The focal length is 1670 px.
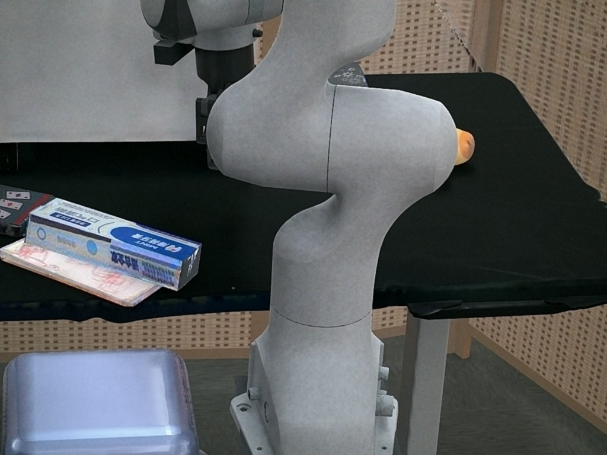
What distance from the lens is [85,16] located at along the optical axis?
2249 mm

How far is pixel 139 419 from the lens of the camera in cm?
179.4

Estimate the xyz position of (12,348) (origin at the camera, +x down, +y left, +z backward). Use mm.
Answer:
(230, 555, -3190)

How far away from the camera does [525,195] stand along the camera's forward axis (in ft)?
7.86

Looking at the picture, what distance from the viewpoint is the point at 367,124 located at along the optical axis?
1.66 metres

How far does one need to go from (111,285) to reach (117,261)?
0.130ft

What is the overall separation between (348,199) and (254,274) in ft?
1.57

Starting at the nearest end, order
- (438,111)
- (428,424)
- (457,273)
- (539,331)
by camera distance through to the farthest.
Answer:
1. (438,111)
2. (457,273)
3. (428,424)
4. (539,331)

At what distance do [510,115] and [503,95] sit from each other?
0.08 m

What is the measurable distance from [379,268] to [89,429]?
1.788 feet

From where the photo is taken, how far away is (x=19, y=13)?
2234 mm

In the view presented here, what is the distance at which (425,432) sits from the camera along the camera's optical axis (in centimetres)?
263.2

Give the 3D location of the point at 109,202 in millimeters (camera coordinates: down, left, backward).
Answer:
(-34, 267, -2310)

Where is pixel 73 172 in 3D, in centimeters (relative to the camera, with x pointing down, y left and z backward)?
(-7.8, 32.8, -238.8)

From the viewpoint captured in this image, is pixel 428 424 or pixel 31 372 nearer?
pixel 31 372

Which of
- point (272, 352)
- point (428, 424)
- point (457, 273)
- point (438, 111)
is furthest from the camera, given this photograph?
point (428, 424)

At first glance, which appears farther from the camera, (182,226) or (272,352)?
(182,226)

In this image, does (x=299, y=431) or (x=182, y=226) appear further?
(x=182, y=226)

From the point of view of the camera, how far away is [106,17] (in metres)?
2.25

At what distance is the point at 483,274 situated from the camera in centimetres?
218.2

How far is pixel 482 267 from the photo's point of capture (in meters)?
2.20

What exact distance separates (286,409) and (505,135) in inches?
37.51

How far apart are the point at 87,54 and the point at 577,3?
100.0 centimetres
